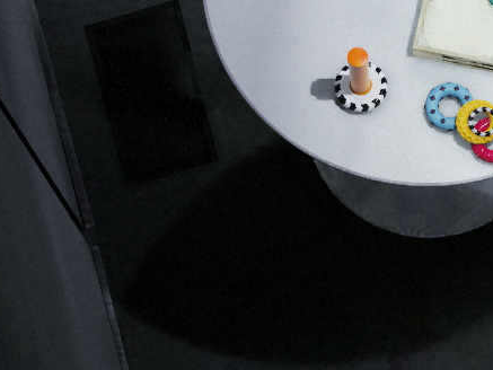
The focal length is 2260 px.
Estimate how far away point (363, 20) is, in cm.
448.7
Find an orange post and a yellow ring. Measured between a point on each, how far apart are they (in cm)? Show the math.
Orange post: pixel (360, 78), depth ≈ 432.0 cm
Yellow ring: pixel (474, 104), depth ≈ 437.2 cm
Gap across the image ≈ 22.5 cm
Depth gap = 437.2 - 432.0 = 5.2 cm
Distance = √(gap across the image² + depth gap²) = √(22.5² + 5.2²) = 23.1 cm
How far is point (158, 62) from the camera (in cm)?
559.3
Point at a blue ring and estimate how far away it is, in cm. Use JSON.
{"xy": [446, 123], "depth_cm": 438.4}
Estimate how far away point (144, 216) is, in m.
5.47
